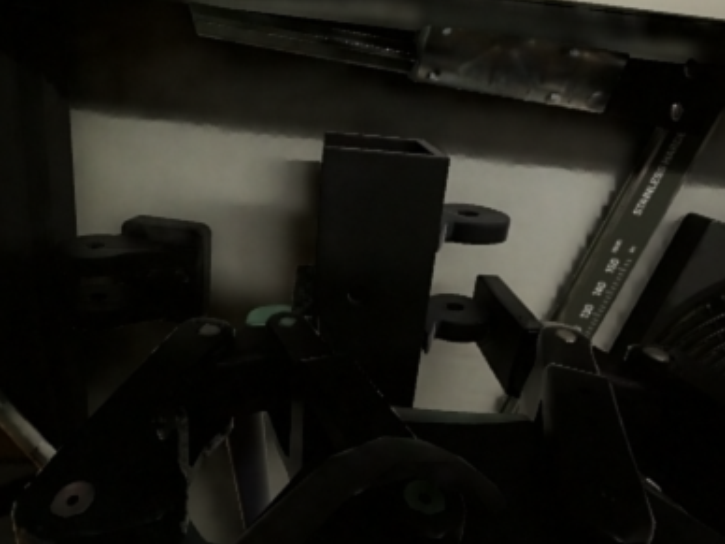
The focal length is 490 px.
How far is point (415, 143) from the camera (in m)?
0.148
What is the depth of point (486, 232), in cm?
13.2
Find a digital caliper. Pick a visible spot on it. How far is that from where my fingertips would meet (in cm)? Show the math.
Where the fingertips would meet: pixel (393, 292), depth: about 16.9 cm
Digital caliper: pixel (645, 202), depth: about 17.4 cm
Forward = object depth - fingertip depth = 17.4 - 16.9 = 0.5 cm
Right of the fingertips: about 9.1 cm
Down from the fingertips: about -3.1 cm
Straight-line distance = sqrt(forward^2 + right^2 + down^2) = sqrt(0.5^2 + 9.1^2 + (-3.1)^2) = 9.6 cm
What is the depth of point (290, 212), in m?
0.185
